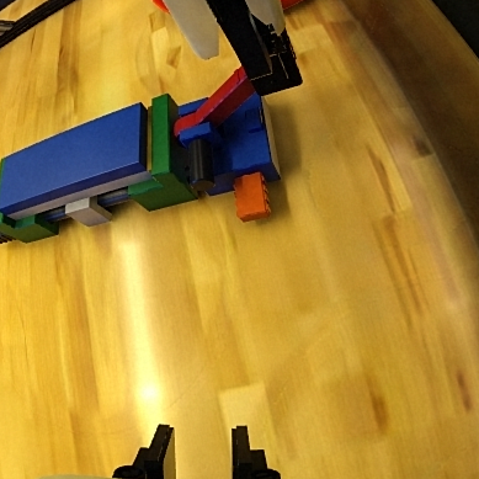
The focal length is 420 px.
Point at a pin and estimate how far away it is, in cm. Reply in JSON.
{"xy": [198, 156], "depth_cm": 29.9}
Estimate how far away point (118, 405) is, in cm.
31.2
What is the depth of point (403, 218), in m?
0.29
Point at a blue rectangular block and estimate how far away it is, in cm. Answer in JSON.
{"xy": [36, 166], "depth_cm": 34.7}
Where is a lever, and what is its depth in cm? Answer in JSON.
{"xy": [232, 96], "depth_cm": 28.1}
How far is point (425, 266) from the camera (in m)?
0.27
